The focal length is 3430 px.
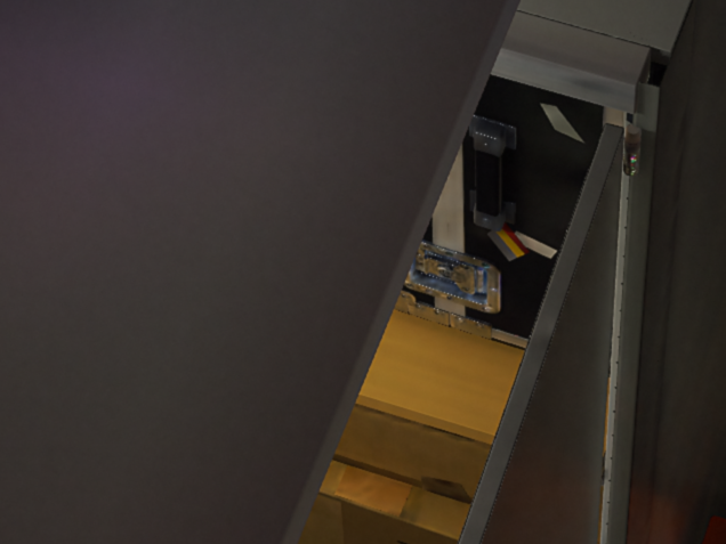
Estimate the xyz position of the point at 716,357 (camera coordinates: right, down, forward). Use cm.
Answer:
(39.9, 9.7, 387.8)

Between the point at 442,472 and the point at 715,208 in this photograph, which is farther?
the point at 442,472

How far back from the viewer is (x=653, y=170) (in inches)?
113.63

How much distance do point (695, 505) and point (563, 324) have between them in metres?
1.431

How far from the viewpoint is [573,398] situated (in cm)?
296.9

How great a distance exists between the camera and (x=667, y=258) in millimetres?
3149

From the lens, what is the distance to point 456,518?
3.775m

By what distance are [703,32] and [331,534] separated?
1.105 meters

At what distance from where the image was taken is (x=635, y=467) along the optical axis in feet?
11.105

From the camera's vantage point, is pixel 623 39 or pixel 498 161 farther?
pixel 498 161

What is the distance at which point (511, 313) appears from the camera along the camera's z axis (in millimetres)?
3458

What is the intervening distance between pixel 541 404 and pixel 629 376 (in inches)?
17.71

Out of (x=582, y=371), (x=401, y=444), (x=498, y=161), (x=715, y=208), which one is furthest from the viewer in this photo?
(x=401, y=444)

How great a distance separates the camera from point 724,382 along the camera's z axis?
4058 millimetres

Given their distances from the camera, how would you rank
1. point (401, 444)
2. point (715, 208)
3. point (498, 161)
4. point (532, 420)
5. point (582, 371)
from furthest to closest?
point (401, 444) → point (715, 208) → point (498, 161) → point (582, 371) → point (532, 420)

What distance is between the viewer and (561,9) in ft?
9.250

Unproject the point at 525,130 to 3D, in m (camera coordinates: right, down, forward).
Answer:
(0.150, -0.130, 3.157)

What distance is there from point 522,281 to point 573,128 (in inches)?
12.10

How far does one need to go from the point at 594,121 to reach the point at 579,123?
0.058ft

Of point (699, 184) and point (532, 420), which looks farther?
point (699, 184)

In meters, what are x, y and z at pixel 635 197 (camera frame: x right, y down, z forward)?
(0.233, -0.063, 2.933)

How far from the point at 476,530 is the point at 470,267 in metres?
0.796

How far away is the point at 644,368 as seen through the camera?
3224mm
